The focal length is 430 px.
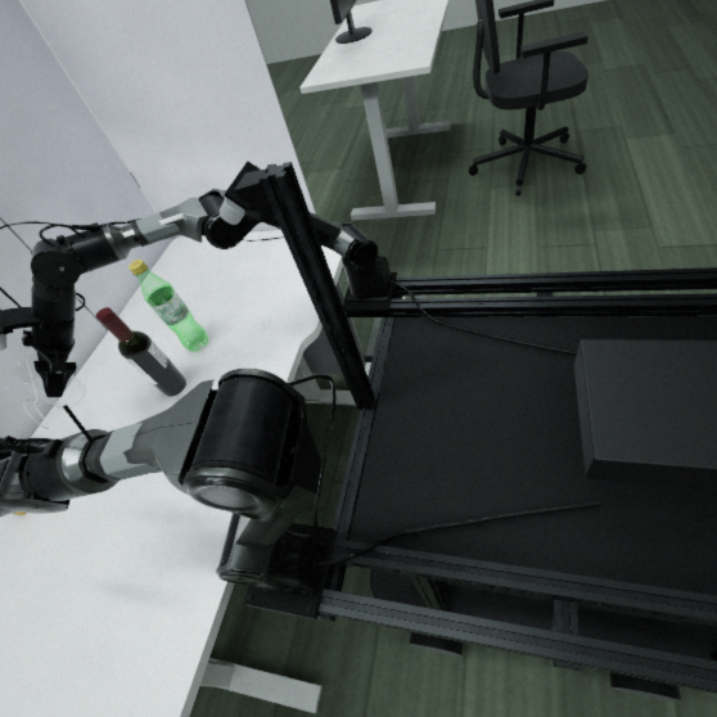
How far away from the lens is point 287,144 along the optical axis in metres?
1.083

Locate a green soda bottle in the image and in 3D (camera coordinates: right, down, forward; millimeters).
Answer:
[188, 330], at (-385, -62, 984)

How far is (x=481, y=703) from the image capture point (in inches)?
42.05

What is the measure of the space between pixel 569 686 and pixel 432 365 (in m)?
0.927

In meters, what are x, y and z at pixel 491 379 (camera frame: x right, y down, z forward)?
(0.255, 0.041, 0.809)

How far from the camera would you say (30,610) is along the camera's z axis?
71.7 cm

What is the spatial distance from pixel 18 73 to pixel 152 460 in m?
1.098

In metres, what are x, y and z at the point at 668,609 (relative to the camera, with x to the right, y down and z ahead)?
(0.387, 0.313, 0.512)

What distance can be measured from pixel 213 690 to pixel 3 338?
45.42 inches

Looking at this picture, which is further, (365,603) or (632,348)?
(632,348)

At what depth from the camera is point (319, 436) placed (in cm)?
169.2

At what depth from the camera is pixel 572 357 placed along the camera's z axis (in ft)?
2.618

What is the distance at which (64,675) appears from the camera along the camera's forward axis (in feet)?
2.101

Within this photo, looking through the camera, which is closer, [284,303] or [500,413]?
[500,413]

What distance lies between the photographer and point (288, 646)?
1253 millimetres

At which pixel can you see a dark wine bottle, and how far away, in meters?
(139, 341), 0.845 meters

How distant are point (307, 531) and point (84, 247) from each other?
1.799 ft

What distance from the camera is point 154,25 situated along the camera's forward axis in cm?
94.3
